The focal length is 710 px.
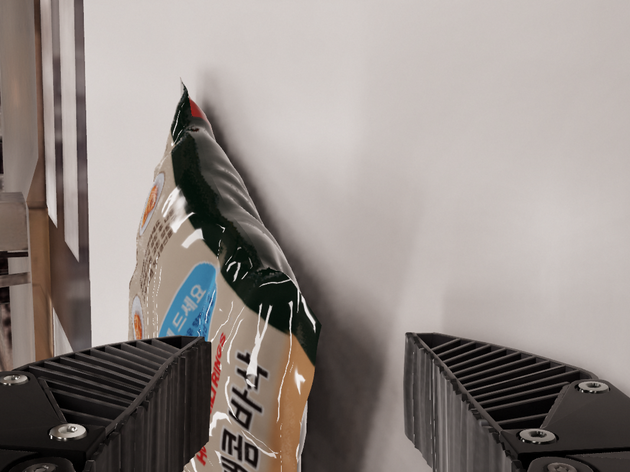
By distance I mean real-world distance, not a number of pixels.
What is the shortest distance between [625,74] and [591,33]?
0.46 inches

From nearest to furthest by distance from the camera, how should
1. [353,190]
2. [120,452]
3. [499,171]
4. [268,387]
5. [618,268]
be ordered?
[120,452] < [618,268] < [499,171] < [268,387] < [353,190]

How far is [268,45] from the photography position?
26.3 centimetres

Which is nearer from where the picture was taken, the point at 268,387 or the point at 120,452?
the point at 120,452

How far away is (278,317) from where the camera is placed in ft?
0.587

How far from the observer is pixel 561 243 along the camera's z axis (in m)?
0.146

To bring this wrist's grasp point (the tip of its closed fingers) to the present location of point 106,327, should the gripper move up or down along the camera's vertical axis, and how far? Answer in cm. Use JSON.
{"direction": "down", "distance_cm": 3.7}

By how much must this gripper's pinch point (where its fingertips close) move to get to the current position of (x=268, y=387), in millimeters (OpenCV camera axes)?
(-11, 5, 13)

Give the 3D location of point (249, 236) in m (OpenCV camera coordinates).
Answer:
(-0.019, 0.000, 0.211)

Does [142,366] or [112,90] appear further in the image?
[112,90]

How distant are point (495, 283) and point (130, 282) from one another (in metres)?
0.163

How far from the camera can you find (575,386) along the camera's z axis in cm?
12.7

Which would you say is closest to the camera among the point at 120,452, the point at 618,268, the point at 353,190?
the point at 120,452

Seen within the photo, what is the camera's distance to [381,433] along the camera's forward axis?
0.697 feet

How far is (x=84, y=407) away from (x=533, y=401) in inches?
3.05

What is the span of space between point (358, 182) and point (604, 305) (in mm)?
93

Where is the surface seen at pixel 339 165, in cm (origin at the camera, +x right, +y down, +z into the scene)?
(0.8, -2.2, 22.3)

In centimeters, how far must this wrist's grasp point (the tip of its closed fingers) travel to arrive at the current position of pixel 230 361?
3.0

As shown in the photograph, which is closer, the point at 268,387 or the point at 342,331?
the point at 268,387

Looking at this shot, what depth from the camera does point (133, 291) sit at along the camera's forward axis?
27.2 centimetres

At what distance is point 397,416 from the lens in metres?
0.204

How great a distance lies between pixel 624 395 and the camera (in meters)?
0.121

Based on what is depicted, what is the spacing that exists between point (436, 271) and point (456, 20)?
2.44 inches

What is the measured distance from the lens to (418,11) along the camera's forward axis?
18.2 cm

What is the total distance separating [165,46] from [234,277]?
0.699 ft

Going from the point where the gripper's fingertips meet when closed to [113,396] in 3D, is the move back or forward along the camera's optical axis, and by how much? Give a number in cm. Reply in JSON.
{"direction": "back", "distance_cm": 5.1}

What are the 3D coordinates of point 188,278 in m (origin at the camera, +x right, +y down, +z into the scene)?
(-0.040, 0.013, 0.226)
